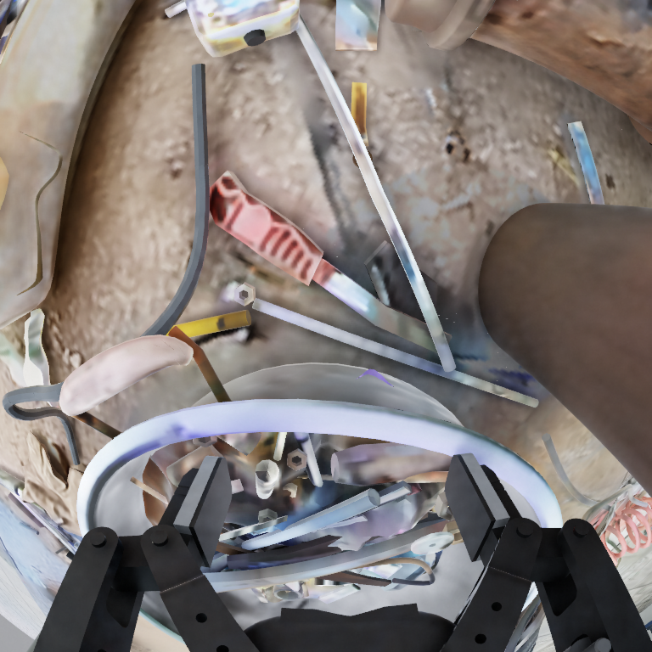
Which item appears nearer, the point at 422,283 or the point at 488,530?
the point at 488,530

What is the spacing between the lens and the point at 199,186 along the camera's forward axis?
18.4cm

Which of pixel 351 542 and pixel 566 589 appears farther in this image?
pixel 351 542

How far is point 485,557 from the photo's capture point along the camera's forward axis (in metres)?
0.08

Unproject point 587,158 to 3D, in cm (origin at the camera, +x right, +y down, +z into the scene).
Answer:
(20.9, -13.5, 18.4)

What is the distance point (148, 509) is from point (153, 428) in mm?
154

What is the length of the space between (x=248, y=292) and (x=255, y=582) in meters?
0.21

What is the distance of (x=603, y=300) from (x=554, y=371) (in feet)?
0.16

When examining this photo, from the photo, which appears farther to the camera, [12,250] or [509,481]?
[12,250]

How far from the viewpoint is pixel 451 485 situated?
0.365 feet

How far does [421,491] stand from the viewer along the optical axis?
0.18 meters

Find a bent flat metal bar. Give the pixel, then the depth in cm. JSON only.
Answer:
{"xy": [363, 559], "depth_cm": 18.9}

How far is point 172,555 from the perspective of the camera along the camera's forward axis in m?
0.07

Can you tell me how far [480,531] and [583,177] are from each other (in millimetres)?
265

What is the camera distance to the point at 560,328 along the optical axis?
0.13 metres

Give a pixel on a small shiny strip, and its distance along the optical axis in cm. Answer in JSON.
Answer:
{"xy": [586, 167], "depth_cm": 18.7}

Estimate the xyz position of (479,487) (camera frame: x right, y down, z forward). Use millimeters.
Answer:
(50, 53, 91)

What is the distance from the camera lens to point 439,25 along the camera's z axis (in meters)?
0.11

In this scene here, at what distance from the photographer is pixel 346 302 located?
0.685ft
